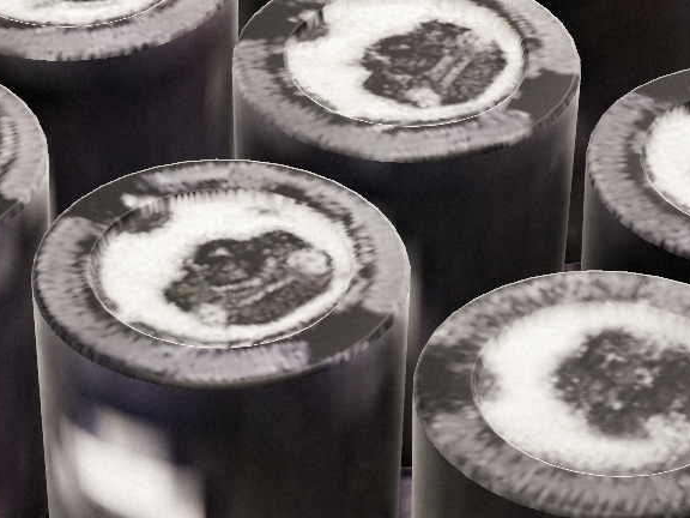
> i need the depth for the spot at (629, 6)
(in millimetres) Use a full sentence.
The camera sees the spot at (629, 6) at a depth of 650 mm.
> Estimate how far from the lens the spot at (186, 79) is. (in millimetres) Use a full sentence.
By my estimate, the spot at (186, 79) is 630 mm from the camera.
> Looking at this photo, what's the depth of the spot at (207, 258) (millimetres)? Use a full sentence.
Along the camera's viewing axis, the spot at (207, 258) is 572 mm out.
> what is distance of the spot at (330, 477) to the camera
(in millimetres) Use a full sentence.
The image puts the spot at (330, 477) at a depth of 562 mm.
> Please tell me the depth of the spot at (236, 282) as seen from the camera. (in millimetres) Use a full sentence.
The camera sees the spot at (236, 282) at a depth of 567 mm.
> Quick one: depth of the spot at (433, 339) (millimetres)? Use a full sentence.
Measured from the camera, the spot at (433, 339) is 552 mm away.
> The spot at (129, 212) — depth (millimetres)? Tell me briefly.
The spot at (129, 212) is at a depth of 578 mm.
